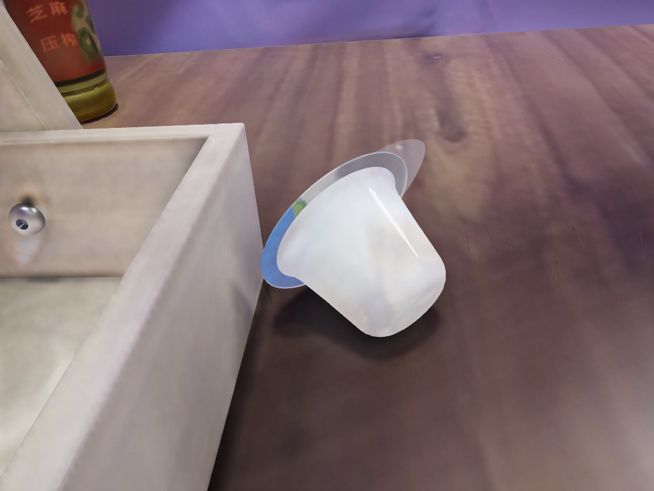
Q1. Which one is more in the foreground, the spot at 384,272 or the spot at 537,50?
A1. spot at 384,272

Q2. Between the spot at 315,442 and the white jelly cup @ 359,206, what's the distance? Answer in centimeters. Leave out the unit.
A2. 5.5

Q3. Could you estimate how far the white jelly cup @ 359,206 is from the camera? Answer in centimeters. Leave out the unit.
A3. 13.7

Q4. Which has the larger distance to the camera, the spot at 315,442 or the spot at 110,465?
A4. spot at 315,442

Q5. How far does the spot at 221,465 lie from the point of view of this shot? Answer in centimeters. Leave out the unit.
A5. 12.1

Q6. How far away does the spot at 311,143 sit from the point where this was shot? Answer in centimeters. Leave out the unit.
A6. 26.2

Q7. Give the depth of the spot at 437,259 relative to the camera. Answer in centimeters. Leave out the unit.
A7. 13.8

